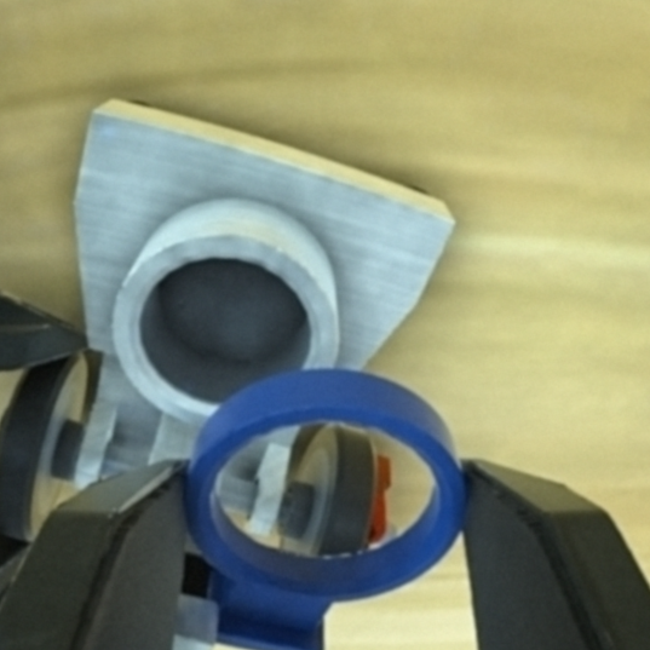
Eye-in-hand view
Relative to the camera, the spot at pixel (176, 55) sits at a depth of 0.120 m.
The hoop located at (280, 608) is at a depth of 0.089 m.
The hoop located at (280, 608) lies at a distance from the spot at pixel (562, 294) of about 0.104 m.
Between the spot at pixel (283, 243) and the spot at pixel (562, 294), the one more in the foreground is the spot at pixel (283, 243).
The depth of the spot at pixel (230, 270) is 0.121 m.
